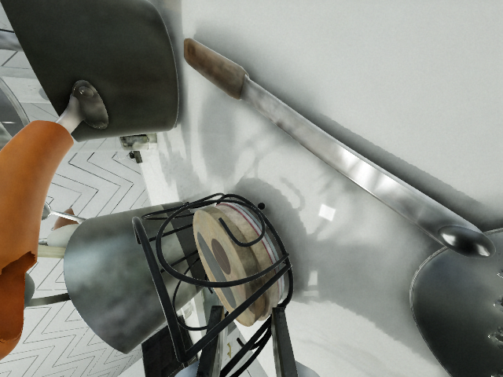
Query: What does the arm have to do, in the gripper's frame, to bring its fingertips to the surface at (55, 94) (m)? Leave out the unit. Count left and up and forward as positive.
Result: [0.164, 0.141, 0.083]
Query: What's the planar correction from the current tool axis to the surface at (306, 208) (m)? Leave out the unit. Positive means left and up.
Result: [-0.036, 0.065]
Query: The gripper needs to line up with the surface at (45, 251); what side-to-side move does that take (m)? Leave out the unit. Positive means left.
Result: 0.244
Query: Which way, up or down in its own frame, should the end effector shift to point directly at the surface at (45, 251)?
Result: down
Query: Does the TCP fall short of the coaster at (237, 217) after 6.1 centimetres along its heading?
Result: No
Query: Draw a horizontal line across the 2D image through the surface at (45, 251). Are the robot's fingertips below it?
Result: Yes
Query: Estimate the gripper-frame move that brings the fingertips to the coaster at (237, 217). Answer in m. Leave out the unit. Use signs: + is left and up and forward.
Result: [0.008, 0.050, 0.034]
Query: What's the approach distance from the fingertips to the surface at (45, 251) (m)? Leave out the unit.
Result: 0.080
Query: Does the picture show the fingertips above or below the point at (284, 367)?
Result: Above
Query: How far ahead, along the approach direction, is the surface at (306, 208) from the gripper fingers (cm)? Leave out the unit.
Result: 2.0
